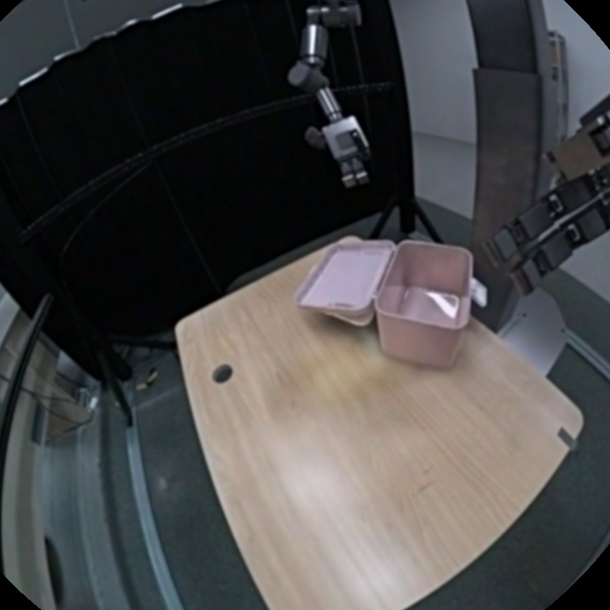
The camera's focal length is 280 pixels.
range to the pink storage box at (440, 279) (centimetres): 56.4
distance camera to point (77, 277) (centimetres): 118.5
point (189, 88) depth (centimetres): 99.2
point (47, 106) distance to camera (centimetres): 63.7
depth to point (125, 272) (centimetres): 128.1
